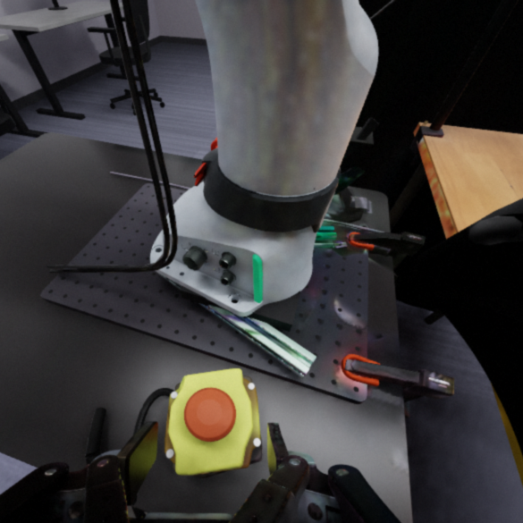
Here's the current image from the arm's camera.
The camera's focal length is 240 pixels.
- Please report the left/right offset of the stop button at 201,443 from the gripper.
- left by 1.4 centimeters
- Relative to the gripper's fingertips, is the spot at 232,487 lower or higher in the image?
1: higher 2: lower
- 2: lower
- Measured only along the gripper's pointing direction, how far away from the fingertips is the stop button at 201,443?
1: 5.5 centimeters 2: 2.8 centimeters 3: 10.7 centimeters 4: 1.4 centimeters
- 1: 5.5 centimeters
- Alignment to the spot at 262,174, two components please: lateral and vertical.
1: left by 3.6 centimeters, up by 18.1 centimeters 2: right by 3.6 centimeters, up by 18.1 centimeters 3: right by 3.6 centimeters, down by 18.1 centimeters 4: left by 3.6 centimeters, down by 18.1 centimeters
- 2: right by 3.6 centimeters, up by 18.1 centimeters
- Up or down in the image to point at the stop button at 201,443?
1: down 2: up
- 1: down
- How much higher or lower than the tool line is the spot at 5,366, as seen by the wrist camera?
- up by 1.1 centimeters
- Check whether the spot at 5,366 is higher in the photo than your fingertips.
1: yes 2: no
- 1: yes
